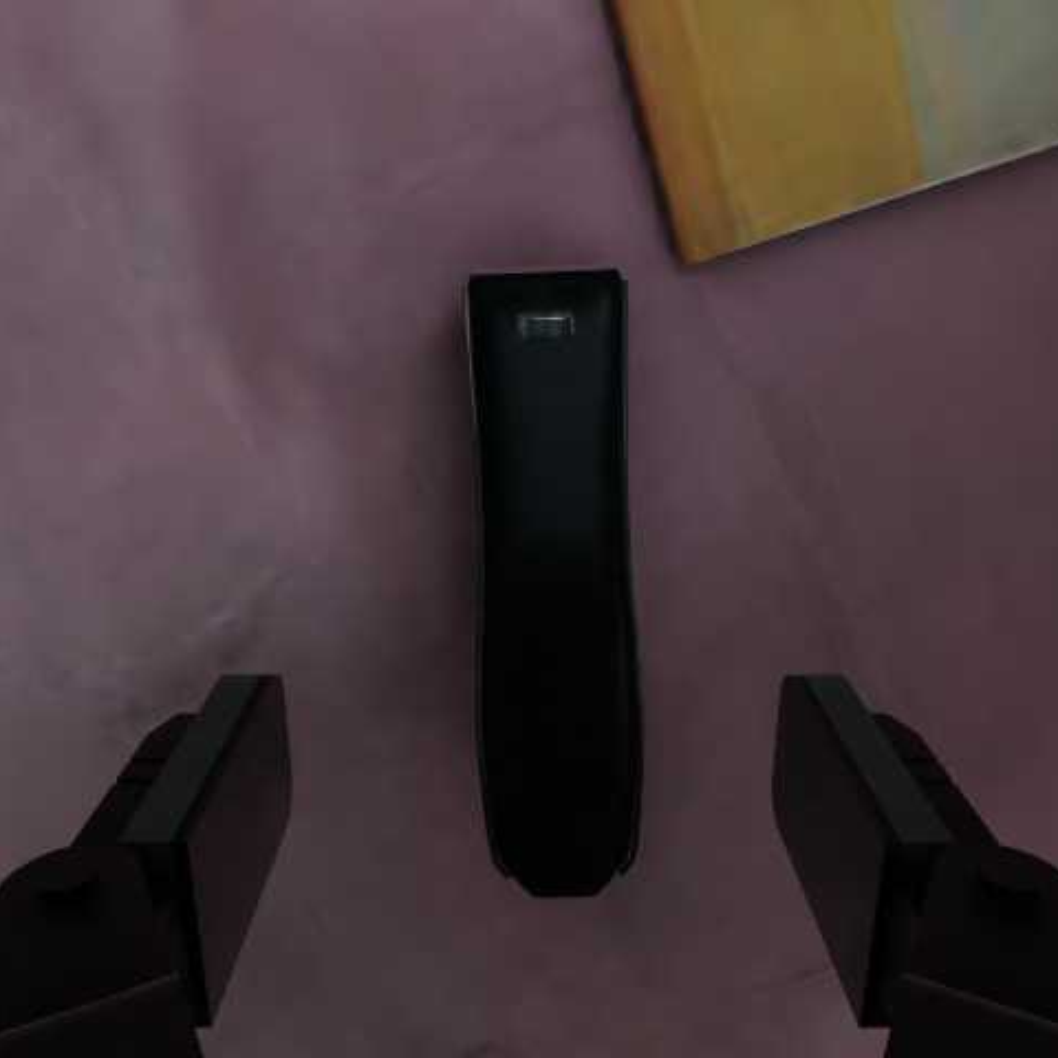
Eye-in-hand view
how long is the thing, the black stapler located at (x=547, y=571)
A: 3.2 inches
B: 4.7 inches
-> B: 4.7 inches
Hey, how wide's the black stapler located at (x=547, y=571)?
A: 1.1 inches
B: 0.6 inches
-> A: 1.1 inches
